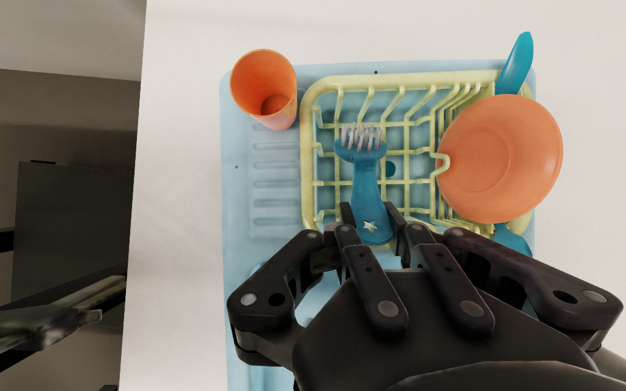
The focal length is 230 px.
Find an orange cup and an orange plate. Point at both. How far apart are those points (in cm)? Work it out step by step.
Orange cup: pixel (256, 85), depth ≈ 16.8 cm
Orange plate: pixel (486, 168), depth ≈ 17.3 cm
Offset across the image ≈ 18.2 cm
Depth offset = 17.3 - 16.8 = 0.5 cm
Total distance = √(offset across the image² + depth offset²) = √(18.2² + 0.5²) = 18.2 cm
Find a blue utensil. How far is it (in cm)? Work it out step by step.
Position in the image: (519, 63)
Edge pixels: (506, 60), (528, 71)
Size in the image = √((528 - 506)² + (71 - 60)²) = 25 px
Actual size ≈ 1.7 cm
Distance = focal length × actual size / size in the image = 230 × 1.7 / 25 = 15.6 cm
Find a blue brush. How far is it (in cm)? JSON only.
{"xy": [364, 156], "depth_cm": 16.0}
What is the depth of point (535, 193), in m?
0.147
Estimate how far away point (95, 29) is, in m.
0.623
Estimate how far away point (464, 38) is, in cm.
28.5
